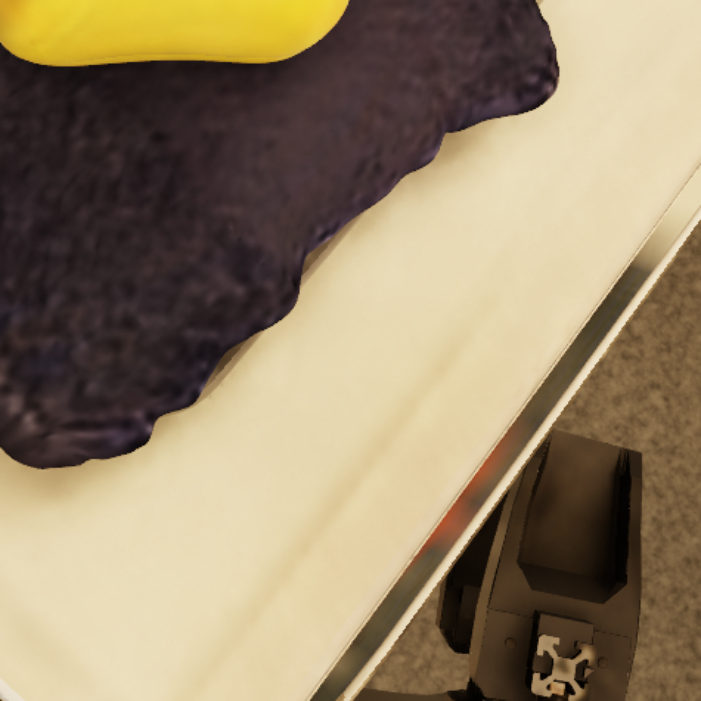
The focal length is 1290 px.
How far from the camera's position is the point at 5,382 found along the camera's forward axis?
208 mm

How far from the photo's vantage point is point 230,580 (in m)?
0.221

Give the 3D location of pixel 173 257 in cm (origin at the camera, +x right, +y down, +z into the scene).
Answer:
(-2.9, -1.5, 21.1)

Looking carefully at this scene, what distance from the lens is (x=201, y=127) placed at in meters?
0.214

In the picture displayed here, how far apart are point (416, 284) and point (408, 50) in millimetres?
43

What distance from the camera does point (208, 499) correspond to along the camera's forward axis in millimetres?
223

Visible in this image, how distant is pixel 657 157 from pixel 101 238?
110mm

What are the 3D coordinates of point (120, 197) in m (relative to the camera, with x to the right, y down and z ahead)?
(-0.038, -0.025, 0.211)

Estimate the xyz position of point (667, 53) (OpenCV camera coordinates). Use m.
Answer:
(0.063, -0.059, 0.257)

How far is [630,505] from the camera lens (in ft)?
0.825

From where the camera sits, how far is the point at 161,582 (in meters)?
0.219

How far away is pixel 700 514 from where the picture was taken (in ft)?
3.115

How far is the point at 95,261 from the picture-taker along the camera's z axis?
212 millimetres

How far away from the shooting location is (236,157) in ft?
0.703

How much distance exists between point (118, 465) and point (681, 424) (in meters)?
0.792
